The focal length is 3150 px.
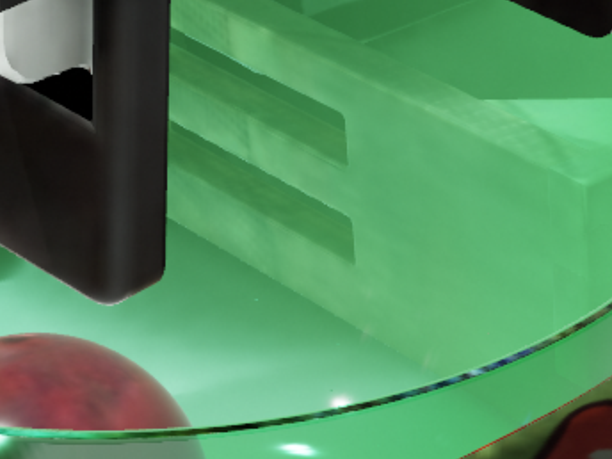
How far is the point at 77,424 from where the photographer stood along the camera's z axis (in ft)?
1.466

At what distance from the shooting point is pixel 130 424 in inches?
17.77

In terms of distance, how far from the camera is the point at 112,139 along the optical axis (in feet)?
0.980

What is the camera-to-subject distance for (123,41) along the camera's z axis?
293 millimetres
